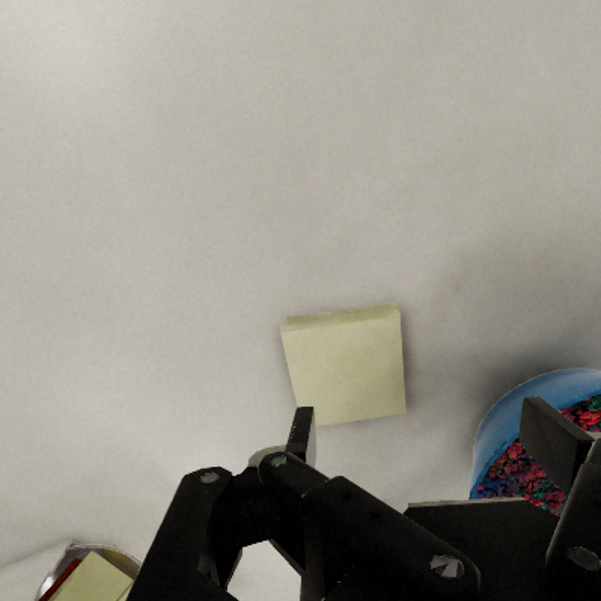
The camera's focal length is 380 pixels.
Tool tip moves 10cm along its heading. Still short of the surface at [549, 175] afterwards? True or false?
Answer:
false
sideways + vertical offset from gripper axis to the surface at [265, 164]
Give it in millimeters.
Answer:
71mm to the left and 110mm up
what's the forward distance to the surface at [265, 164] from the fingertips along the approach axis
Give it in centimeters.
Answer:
7.3cm
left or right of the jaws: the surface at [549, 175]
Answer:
right
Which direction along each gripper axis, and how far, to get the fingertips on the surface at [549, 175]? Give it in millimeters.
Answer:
86mm to the right, 106mm up and 79mm forward
